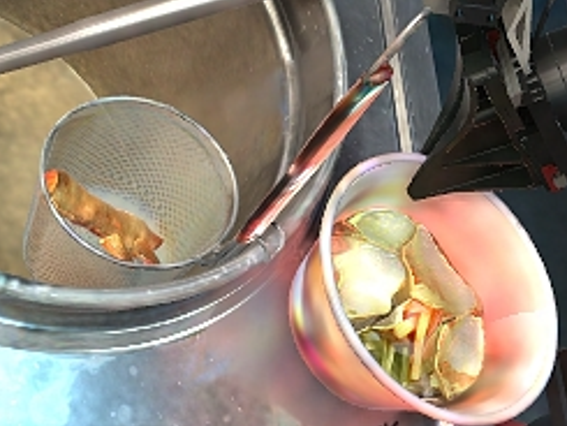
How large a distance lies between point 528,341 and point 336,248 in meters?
0.130

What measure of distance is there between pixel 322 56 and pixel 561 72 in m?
0.198

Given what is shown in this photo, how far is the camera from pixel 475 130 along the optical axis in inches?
24.33

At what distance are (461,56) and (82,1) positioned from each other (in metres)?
0.429

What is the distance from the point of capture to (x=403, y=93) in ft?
2.588

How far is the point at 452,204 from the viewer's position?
671 millimetres

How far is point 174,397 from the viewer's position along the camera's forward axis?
0.589 metres

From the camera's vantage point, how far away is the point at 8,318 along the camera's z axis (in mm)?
540

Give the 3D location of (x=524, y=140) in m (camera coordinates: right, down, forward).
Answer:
(0.132, -0.041, 0.590)

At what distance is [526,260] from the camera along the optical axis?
66.5 cm

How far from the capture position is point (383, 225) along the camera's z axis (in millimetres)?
653

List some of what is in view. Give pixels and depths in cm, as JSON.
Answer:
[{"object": "mesh strainer basket", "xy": [102, 142], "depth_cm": 72.7}, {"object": "food", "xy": [457, 364], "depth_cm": 64.2}]

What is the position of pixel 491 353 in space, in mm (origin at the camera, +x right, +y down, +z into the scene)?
(127, 86, 662)

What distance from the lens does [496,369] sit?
649mm
